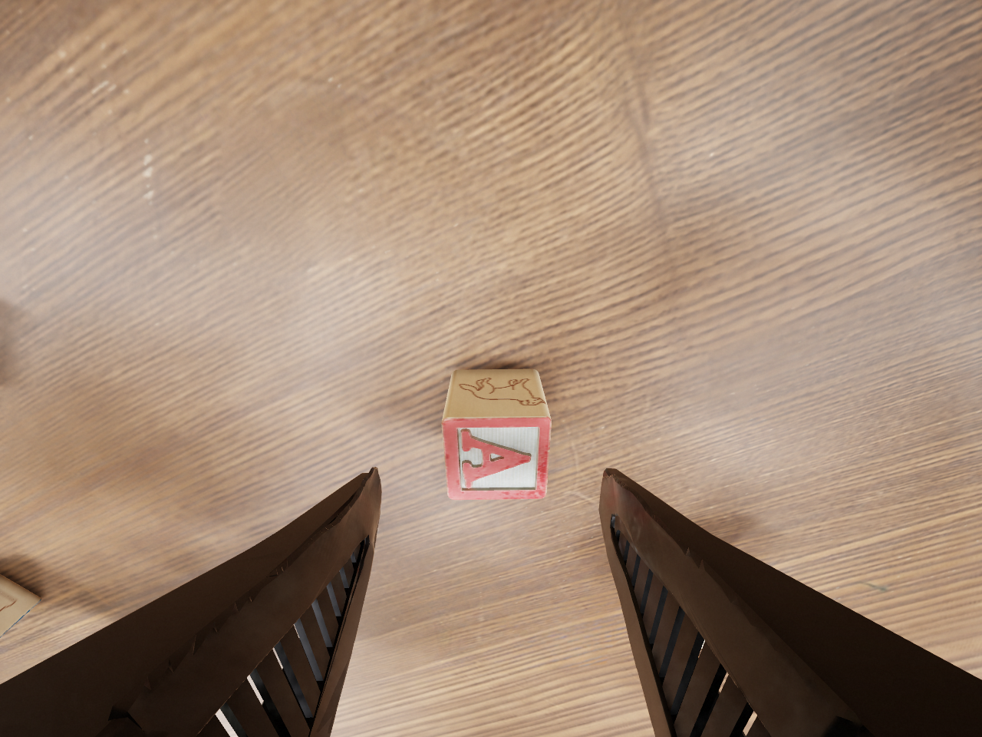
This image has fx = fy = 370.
**Question:** What's the minimum gripper opening that fits around the red topped cube at [507, 457]? (in millimeters) Return JSON.
**Answer:** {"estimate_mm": 30}

